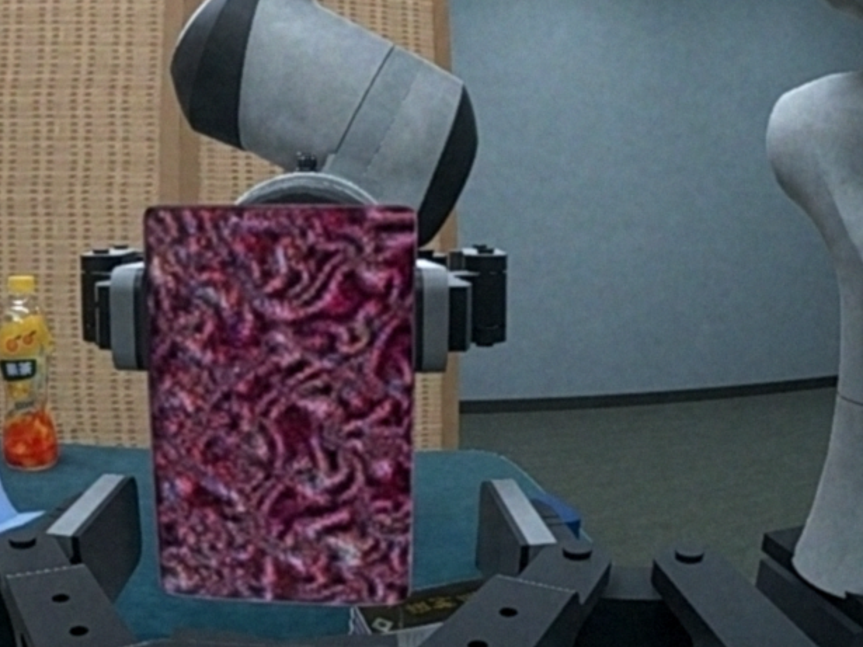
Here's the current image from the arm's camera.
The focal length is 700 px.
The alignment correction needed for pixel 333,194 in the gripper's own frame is 0.4 cm to the right and 7.9 cm up.
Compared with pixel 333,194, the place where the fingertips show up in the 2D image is lower.
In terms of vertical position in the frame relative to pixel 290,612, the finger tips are further up.
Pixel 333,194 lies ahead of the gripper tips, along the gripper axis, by 11.0 cm.
